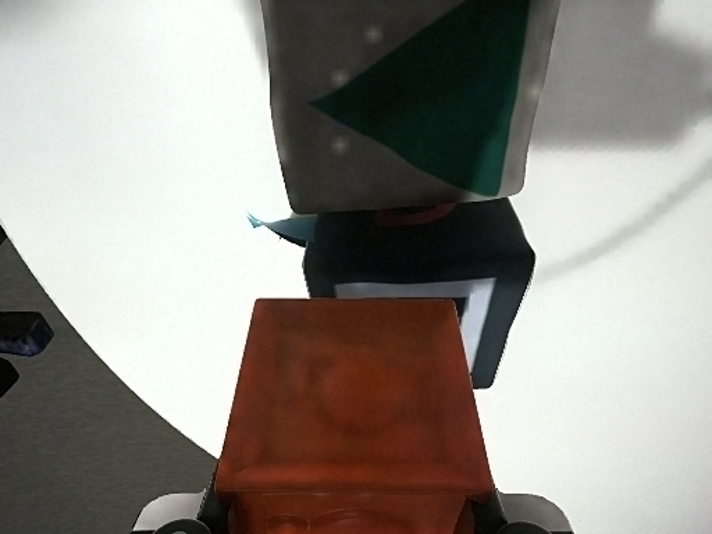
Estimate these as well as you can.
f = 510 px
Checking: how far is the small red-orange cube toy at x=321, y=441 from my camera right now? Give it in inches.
4.2 in
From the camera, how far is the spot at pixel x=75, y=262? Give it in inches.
10.9 in
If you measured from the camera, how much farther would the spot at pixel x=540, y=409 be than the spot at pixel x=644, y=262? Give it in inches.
3.5 in
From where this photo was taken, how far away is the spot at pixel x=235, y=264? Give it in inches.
11.0 in
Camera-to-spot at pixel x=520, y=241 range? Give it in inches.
7.1 in
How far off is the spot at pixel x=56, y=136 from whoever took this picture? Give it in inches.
9.0 in
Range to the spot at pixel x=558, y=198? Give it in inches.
10.0 in
